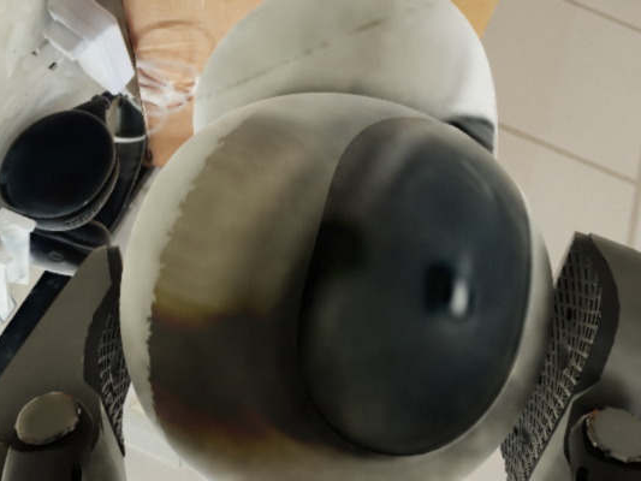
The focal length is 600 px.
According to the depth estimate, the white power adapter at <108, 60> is 50.2 cm from the camera.
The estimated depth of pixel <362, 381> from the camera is 7.6 cm.
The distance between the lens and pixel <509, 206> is 9.0 cm.
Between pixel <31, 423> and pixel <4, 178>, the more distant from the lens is pixel <4, 178>.
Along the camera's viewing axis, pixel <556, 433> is 8.9 cm out.
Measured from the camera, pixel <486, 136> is 12.9 cm away.
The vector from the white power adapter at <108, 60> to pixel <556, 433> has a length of 49.8 cm.
